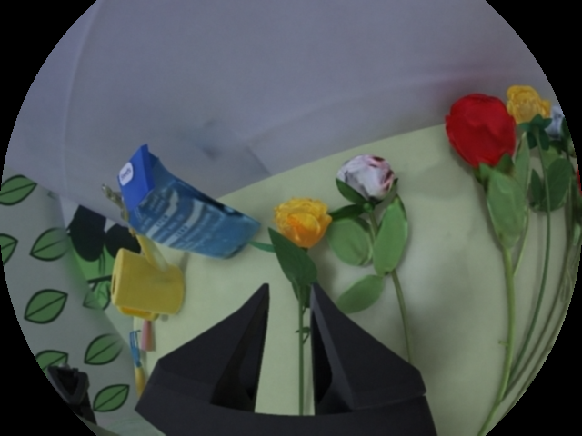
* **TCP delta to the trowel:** left 30 cm / down 28 cm / forward 7 cm
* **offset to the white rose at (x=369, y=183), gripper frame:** right 6 cm / up 5 cm / forward 6 cm
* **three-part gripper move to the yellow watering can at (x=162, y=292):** left 20 cm / down 13 cm / forward 10 cm
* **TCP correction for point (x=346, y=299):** right 5 cm / down 4 cm
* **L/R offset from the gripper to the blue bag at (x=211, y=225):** left 8 cm
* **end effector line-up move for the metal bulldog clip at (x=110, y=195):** left 20 cm / up 4 cm
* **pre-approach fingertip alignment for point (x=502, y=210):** right 15 cm / up 5 cm
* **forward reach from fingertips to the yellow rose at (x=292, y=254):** 5 cm
